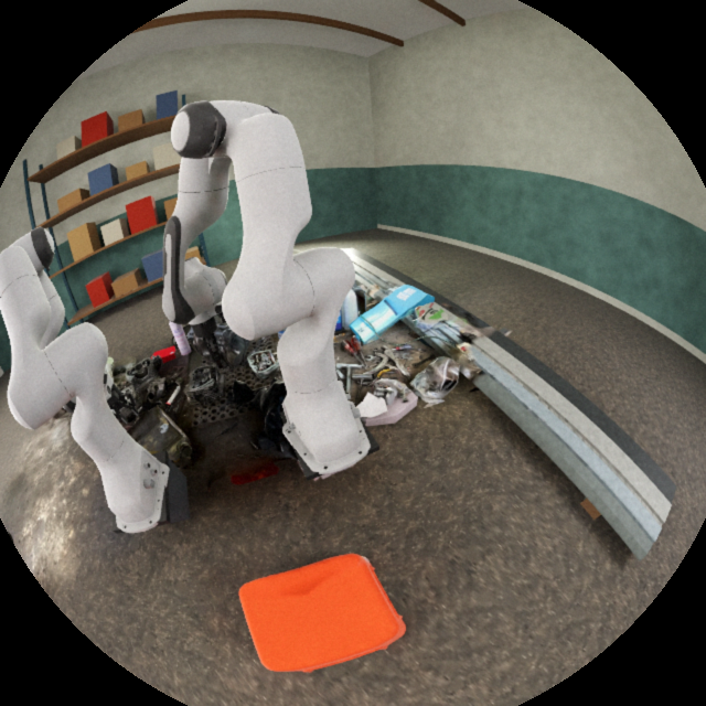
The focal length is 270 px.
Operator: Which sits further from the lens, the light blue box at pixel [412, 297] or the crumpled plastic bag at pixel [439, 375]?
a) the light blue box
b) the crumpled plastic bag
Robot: a)
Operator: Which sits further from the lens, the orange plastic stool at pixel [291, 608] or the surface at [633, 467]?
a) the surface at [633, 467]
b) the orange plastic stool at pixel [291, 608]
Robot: a)
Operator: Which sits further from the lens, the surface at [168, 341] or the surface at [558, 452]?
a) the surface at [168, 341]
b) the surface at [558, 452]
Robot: a)
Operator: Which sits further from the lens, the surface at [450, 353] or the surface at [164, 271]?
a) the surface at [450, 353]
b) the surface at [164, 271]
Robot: a)
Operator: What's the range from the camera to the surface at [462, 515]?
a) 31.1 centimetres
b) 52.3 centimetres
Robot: b)
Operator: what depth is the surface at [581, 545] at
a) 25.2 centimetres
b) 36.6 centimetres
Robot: b)
